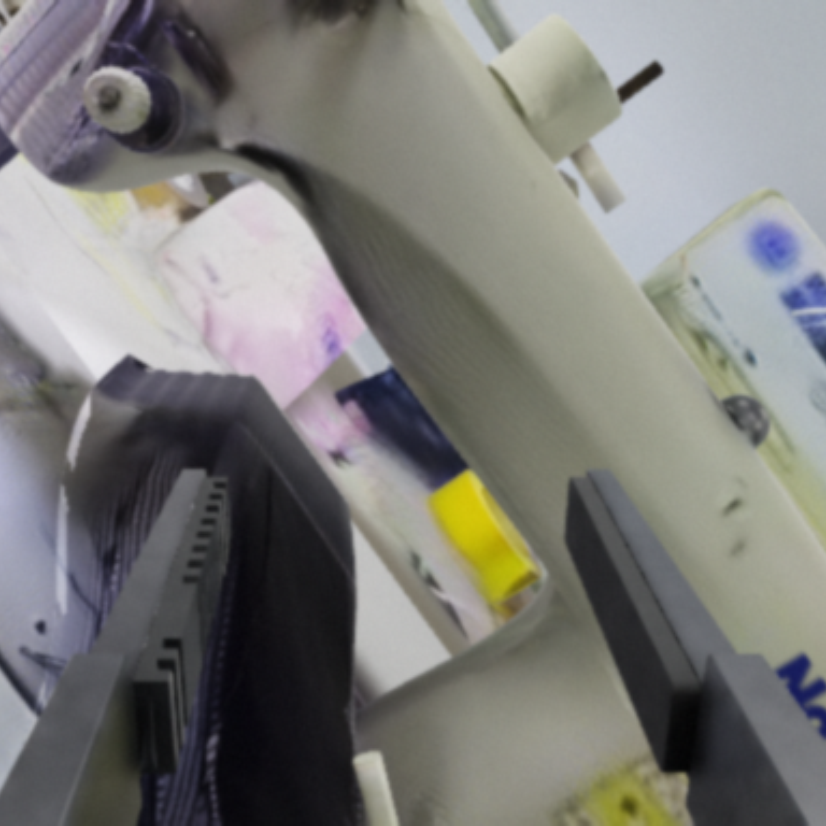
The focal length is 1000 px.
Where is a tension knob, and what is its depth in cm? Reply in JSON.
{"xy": [121, 95], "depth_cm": 29.6}
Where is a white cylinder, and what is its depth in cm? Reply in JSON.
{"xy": [556, 100], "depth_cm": 32.5}
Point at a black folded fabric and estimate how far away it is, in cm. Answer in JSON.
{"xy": [285, 687], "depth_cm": 32.5}
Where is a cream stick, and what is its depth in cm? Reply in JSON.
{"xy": [375, 799], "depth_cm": 32.4}
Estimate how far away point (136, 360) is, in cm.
52.9
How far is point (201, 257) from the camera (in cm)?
64.6
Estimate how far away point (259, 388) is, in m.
0.51
